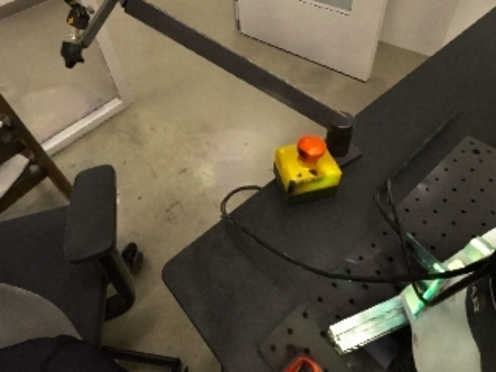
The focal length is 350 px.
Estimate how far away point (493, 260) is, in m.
0.208
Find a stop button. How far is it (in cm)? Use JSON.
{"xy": [307, 157], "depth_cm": 47.5}
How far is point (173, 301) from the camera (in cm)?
119.9
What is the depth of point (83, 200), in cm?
74.3
